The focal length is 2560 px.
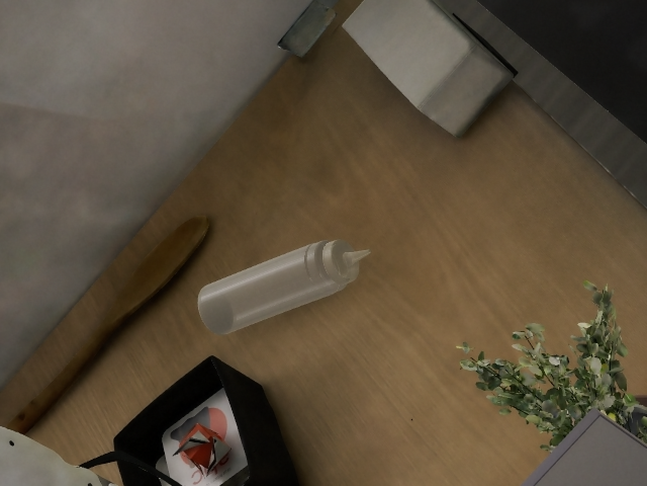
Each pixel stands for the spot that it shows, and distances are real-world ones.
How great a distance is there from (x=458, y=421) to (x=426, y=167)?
286mm

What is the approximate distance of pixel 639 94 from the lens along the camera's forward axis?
2.89 metres

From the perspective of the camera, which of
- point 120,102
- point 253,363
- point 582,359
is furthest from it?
point 120,102

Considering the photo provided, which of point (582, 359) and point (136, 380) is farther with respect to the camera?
point (136, 380)

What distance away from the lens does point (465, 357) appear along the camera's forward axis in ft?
7.35

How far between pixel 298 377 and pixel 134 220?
0.36m

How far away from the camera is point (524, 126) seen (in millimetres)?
2327

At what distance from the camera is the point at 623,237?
218.4 centimetres

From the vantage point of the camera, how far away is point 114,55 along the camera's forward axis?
2.55 m

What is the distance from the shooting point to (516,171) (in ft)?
7.57

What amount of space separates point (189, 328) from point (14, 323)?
23.3 cm

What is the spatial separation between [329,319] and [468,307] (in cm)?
16.8

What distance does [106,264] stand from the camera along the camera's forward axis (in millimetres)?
2658

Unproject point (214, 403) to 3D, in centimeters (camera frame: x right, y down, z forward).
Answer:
(-10.1, 14.9, 237.8)

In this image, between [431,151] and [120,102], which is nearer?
[431,151]

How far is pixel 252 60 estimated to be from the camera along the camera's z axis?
2615mm

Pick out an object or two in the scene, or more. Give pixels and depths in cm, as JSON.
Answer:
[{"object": "green potted plant", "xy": [598, 393], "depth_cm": 187.2}, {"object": "long wooden utensil", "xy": [163, 264], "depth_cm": 256.2}, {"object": "clear squeeze bottle", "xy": [247, 303], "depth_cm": 240.1}]

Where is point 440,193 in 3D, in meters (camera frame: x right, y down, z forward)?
(0.107, -0.045, 2.360)
